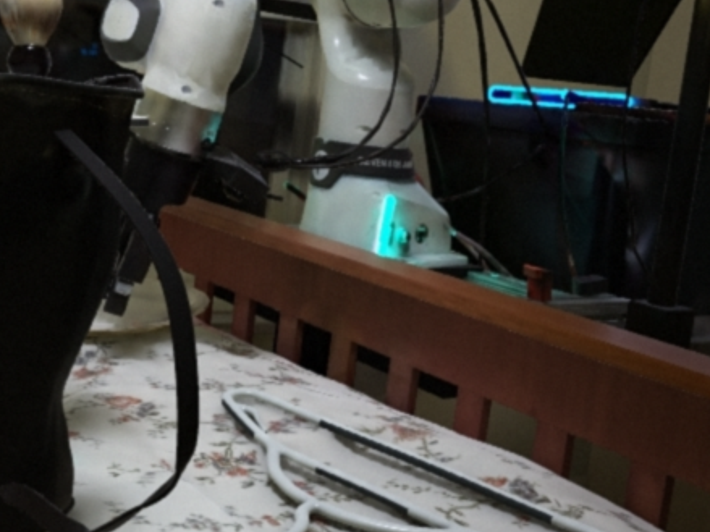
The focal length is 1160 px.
Pixel (x=448, y=285) appears at a camera distance of 44.8 inches.
The segment joining the shaving brush at pixel (x=36, y=20) and the clothing hanger at pixel (x=495, y=494) has a length of 20.4 inches.
distance from pixel (x=579, y=338) to pixel (x=670, y=4) is roughly 25.7 inches
The real-world distance between pixel (x=88, y=396) and pixel (x=170, y=18) is approximately 14.6 inches.
Compared with the shaving brush at pixel (x=36, y=20), pixel (x=170, y=18) is farther from the lens by 7.0 inches.
Judging by eye, pixel (x=88, y=396) is 40.4 inches from the camera.
Measured from the camera, the clothing hanger at pixel (x=495, y=494) is 35.0 inches away.
From where the picture was taken, pixel (x=497, y=466) is about 37.9 inches away.
